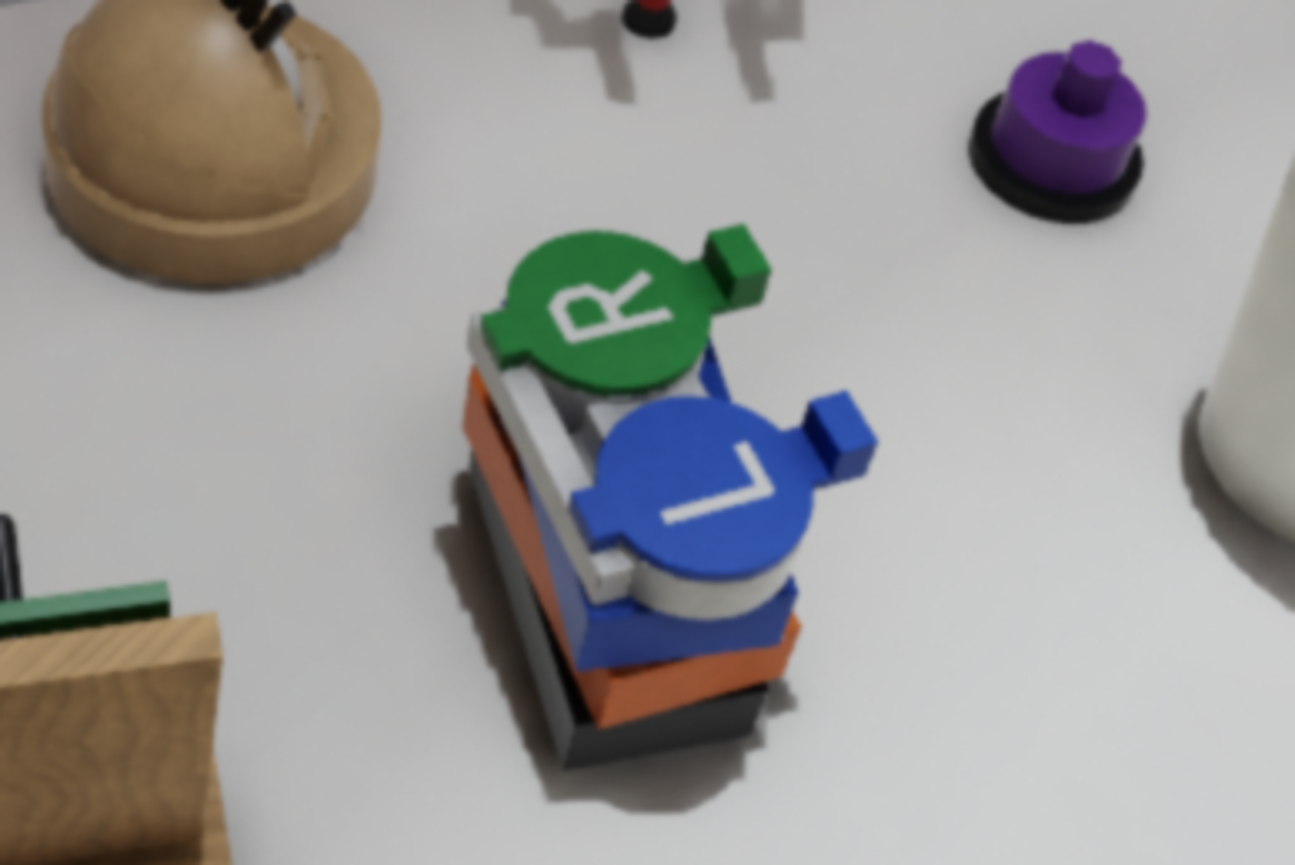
Input: Give your best guess for how wide the purple cylinder is. Answer in cm.
Output: 3.7 cm
Input: Give your best guess for how wide the eye is. Answer in cm.
Output: 8.8 cm
Input: Can you estimate how far the blue box at <622, 622> is from the purple cylinder at <1083, 151> in cm?
Output: 22.8 cm
Input: Order the eye and the blue box at <622, 622> by distance to the camera: which is closest?
Output: The blue box
Input: Distance from the lidded container at <719, 479> to the black rectangular block at <729, 719> in cm?
Output: 7.0 cm
